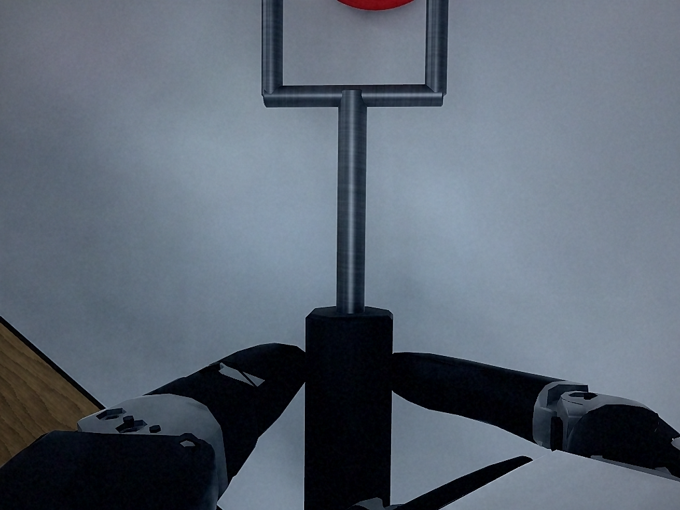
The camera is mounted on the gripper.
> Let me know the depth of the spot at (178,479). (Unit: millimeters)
86 mm.
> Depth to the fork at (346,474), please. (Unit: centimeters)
13.7 cm.
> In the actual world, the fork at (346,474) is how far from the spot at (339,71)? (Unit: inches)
6.0 in.
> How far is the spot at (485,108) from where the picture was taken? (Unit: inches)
9.4 in.
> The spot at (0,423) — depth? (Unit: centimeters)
26.0 cm.
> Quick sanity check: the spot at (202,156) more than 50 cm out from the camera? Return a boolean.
False
